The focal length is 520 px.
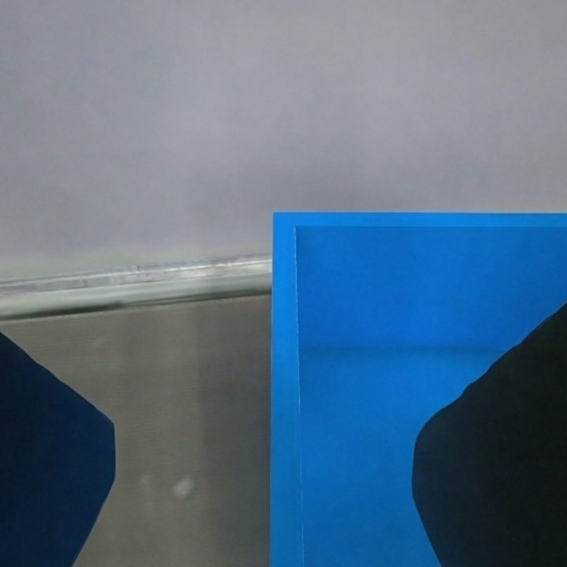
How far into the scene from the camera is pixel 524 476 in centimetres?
5.5

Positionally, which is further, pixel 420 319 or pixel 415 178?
pixel 415 178

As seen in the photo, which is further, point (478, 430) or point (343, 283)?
point (343, 283)

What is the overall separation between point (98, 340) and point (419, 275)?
0.178m

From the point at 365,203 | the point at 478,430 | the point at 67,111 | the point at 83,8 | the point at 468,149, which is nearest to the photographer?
the point at 478,430

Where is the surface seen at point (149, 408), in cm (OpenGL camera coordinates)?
(-6.9, -6.5, -27.2)

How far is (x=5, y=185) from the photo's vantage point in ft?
0.922

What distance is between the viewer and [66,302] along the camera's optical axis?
334 millimetres

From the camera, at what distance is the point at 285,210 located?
0.328m

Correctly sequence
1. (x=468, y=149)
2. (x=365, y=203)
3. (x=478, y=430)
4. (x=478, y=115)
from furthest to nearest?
(x=365, y=203) → (x=468, y=149) → (x=478, y=115) → (x=478, y=430)

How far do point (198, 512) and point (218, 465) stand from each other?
23 mm

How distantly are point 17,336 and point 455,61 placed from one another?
0.900 feet

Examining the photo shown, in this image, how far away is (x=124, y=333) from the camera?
297 millimetres

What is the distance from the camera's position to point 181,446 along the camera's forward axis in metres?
0.261

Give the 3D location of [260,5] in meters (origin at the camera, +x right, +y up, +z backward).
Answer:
(-0.010, 0.117, -0.221)

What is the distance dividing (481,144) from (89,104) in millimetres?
214

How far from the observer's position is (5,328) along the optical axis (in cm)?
29.7

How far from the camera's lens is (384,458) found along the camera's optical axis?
10.09 inches

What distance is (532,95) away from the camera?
11.02 inches

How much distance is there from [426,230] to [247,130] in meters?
0.113

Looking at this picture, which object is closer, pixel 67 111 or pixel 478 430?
pixel 478 430

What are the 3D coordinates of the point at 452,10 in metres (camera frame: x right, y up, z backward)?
(0.075, 0.122, -0.235)

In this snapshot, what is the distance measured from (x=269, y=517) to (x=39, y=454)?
198 millimetres
